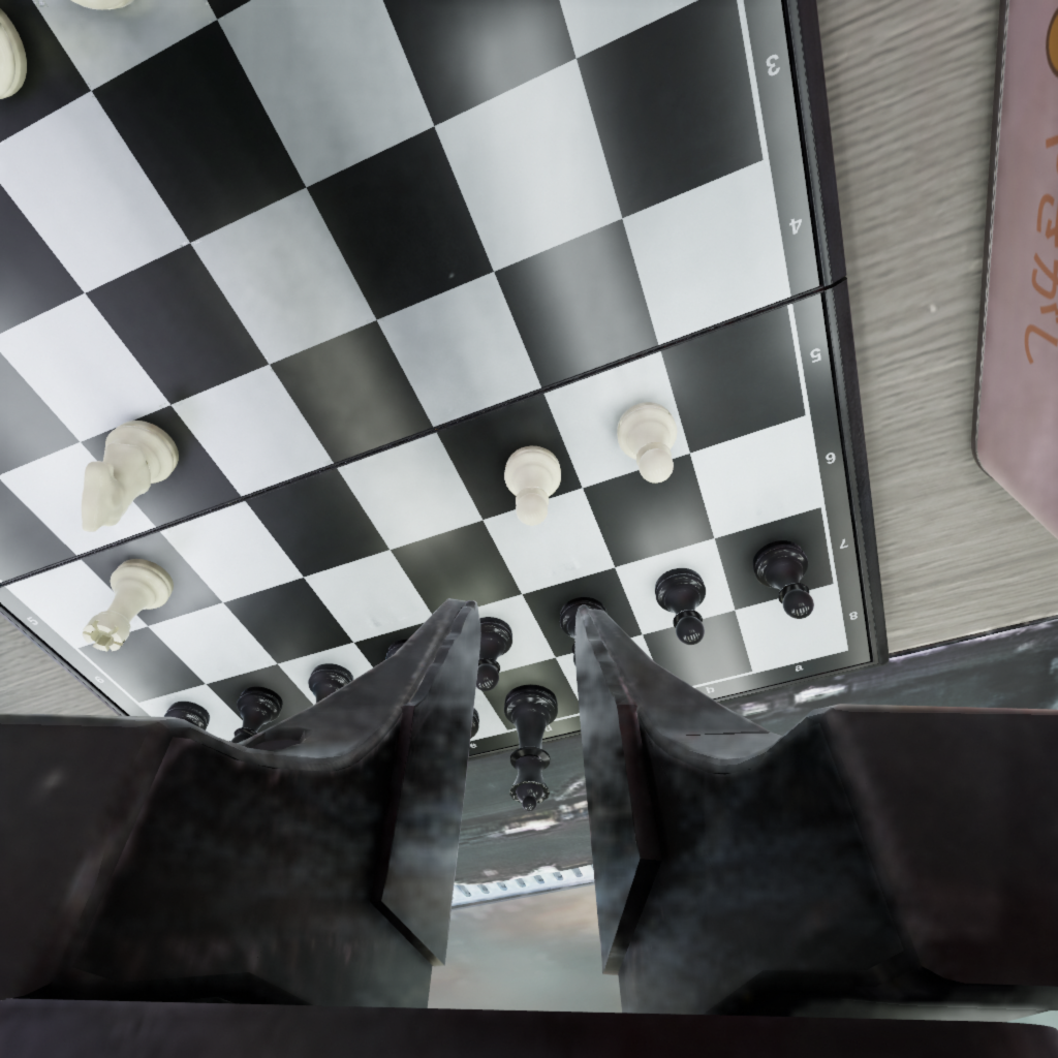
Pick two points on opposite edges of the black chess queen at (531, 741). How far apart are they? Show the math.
Real size ≈ 4.4 cm
Endpoints: (531, 685), (531, 811)
Size in pixels = 811 − 685 = 126 px
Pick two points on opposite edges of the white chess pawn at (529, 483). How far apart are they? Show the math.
Real size ≈ 1.5 cm
Endpoints: (504, 473), (552, 493)
Size in pixels = √((552 − 504)² + (493 − 473)²) = 52 px
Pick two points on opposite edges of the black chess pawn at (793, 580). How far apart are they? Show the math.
Real size ≈ 2.4 cm
Endpoints: (764, 546), (814, 604)
Size in pixels = √((814 − 764)² + (604 − 546)²) = 77 px
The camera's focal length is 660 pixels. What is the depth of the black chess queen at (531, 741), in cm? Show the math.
Depth = focal length × real size / size in pixels = 660 × 4.4 / 126 = 23.0 cm
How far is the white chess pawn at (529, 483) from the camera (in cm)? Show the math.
Depth = focal length × real size / size in pixels = 660 × 1.5 / 52 = 19.0 cm
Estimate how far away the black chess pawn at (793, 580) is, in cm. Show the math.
Depth = focal length × real size / size in pixels = 660 × 2.4 / 77 = 20.6 cm
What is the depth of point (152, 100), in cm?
13.7
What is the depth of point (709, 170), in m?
0.143
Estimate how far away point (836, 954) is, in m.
0.033
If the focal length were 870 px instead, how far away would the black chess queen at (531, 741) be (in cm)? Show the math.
Depth = focal length × real size / size in pixels = 870 × 4.4 / 126 = 30.4 cm
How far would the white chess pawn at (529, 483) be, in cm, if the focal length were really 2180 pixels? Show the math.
Depth = focal length × real size / size in pixels = 2180 × 1.5 / 52 = 62.9 cm
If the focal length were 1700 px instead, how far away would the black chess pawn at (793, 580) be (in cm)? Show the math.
Depth = focal length × real size / size in pixels = 1700 × 2.4 / 77 = 53.0 cm
